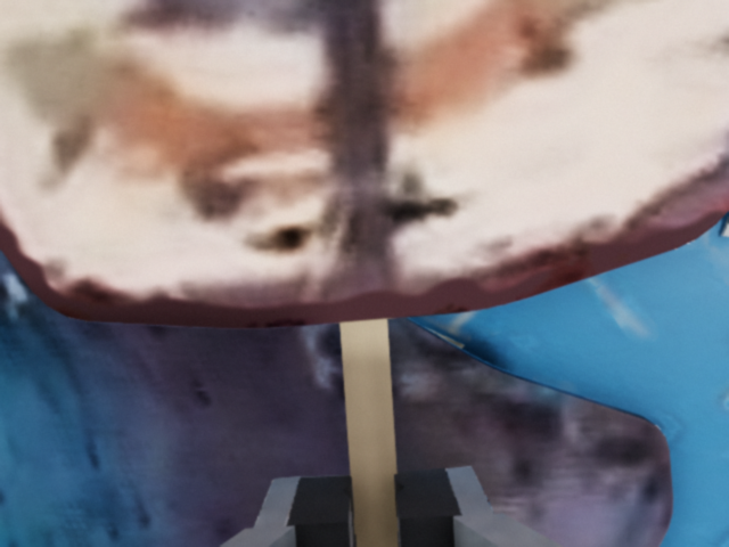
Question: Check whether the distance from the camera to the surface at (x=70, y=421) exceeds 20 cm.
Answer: Nope.

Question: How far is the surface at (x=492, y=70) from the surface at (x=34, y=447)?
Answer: Roughly 13 cm.

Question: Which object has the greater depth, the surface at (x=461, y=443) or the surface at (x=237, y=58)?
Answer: The surface at (x=461, y=443).

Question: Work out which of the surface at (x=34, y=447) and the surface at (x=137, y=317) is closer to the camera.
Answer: The surface at (x=137, y=317).

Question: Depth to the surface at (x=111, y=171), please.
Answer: Roughly 8 cm.

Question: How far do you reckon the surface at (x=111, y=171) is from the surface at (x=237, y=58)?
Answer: Roughly 3 cm.

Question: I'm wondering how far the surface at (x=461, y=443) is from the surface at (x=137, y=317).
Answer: Roughly 8 cm.

